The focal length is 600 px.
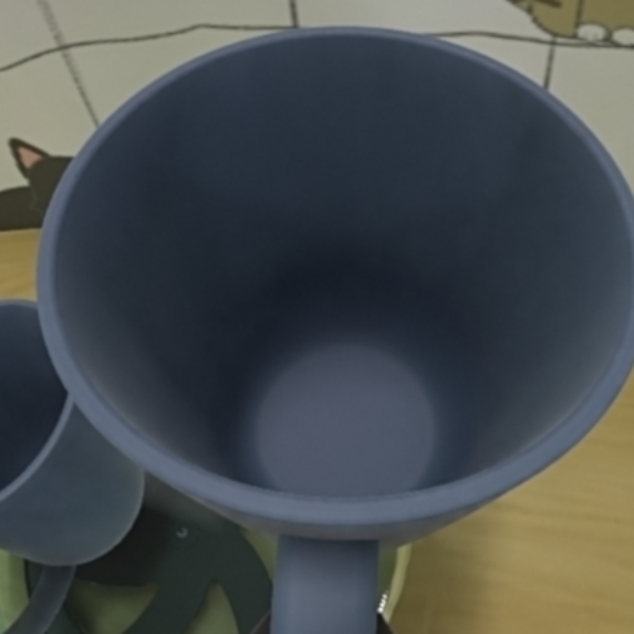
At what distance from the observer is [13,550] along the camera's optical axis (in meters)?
0.19

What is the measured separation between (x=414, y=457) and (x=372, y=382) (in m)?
0.03

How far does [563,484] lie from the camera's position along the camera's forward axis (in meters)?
0.27

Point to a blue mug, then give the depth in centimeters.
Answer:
(392,285), 16.2 centimeters

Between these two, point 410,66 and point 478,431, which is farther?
point 478,431

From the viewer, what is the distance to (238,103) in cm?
11.0

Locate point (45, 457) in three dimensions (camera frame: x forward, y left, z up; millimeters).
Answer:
(166, 84, -40)

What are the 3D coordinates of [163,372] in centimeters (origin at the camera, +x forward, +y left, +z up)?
(12.2, 3.2, -1.1)

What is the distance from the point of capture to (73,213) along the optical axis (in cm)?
8.7

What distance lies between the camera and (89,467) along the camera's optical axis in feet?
0.63

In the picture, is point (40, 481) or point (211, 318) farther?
point (40, 481)

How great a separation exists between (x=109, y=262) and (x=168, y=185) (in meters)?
0.02

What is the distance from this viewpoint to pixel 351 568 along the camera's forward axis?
0.240 ft

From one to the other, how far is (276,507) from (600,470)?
0.855 ft

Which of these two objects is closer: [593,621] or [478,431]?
[478,431]

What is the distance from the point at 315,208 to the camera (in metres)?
0.14

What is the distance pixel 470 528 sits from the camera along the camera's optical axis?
10.11 inches

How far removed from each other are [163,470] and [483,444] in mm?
95
